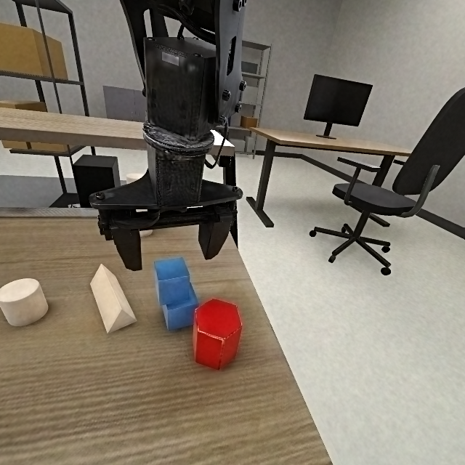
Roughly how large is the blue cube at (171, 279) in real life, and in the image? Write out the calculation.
True size ≈ 4.0 cm
Endpoints: (169, 258), (175, 302)
Size in the image = √((175 − 169)² + (302 − 258)²) = 44 px
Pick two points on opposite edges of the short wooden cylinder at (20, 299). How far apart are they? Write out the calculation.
True size ≈ 4.1 cm
Endpoints: (14, 281), (30, 323)
Size in the image = √((30 − 14)² + (323 − 281)²) = 45 px
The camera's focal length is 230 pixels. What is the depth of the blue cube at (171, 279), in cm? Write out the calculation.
Distance = focal length × true size / size in the image = 230 × 4.0 / 44 = 20.9 cm
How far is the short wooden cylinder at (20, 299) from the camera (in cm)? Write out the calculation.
Distance = focal length × true size / size in the image = 230 × 4.1 / 45 = 21.0 cm
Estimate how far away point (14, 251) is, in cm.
28.8
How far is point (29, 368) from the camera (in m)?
0.18
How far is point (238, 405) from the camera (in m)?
0.17
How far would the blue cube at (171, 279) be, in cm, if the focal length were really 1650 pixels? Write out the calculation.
Distance = focal length × true size / size in the image = 1650 × 4.0 / 44 = 150.0 cm
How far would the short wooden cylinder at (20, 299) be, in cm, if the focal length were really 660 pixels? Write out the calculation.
Distance = focal length × true size / size in the image = 660 × 4.1 / 45 = 60.1 cm
